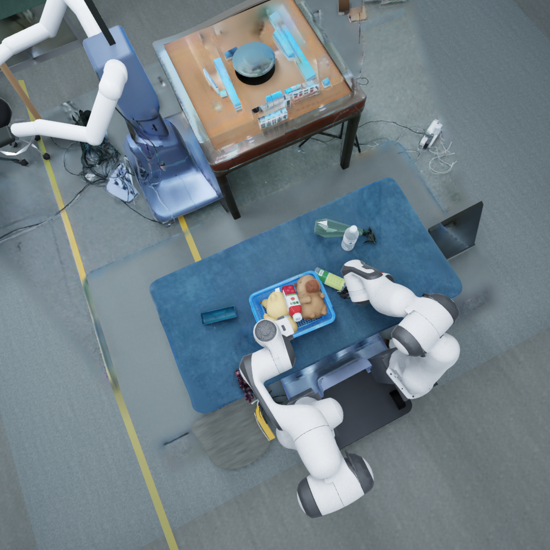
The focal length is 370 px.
Tell me how far into the scene the point at (322, 279) sits, measured from the camera. Reply in plain English. The z-distance from the camera to the point at (322, 279) is 5.8 feet.
Determine the distance from the teal trough near (230, 310) to the green spray bottle near (327, 228). Reply in plain English. A straight line from the teal trough near (230, 310) to the green spray bottle near (327, 228) would be 2.0 feet long.
The teal trough near (230, 310) is how far from the camera? Reply in plain English. The estimated depth of the teal trough near (230, 310) from the camera is 6.0 feet.
what depth is the green spray bottle near (327, 228) at
Reply in plain English. The photo places the green spray bottle near (327, 228) at a depth of 5.9 feet.
